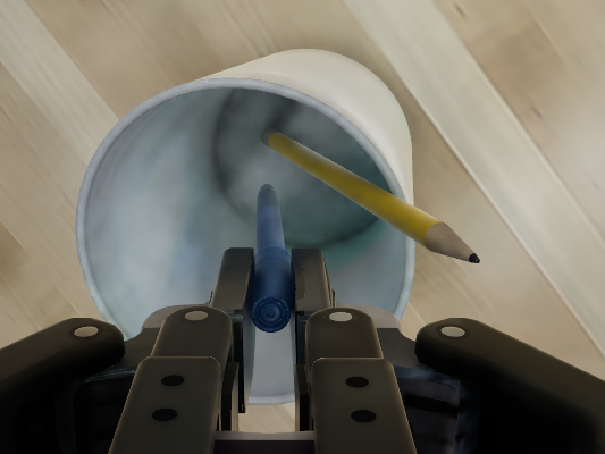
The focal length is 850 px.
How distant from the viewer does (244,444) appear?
0.115m

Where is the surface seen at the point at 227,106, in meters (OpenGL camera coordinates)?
(-0.030, 0.049, -0.343)

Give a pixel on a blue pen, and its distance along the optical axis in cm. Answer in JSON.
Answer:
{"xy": [266, 227], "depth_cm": 23.1}

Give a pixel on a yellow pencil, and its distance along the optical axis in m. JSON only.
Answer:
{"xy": [321, 167], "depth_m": 0.269}

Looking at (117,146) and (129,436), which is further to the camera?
(117,146)

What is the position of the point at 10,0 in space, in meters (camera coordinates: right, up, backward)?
(-0.121, 0.094, -0.350)

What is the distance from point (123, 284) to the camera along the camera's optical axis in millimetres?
266

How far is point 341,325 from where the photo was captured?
143 millimetres

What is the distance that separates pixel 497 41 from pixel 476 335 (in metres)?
0.206

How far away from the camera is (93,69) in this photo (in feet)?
1.161

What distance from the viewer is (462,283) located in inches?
14.01

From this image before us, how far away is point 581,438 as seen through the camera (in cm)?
11.8

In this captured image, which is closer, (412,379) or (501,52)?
(412,379)

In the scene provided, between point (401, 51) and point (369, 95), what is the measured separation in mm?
57

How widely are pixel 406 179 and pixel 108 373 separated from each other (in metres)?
0.135

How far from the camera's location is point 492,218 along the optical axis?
0.344 m

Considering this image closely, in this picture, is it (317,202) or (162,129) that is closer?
(162,129)

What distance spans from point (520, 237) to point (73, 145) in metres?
0.192

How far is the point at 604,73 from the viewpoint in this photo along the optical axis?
12.54 inches
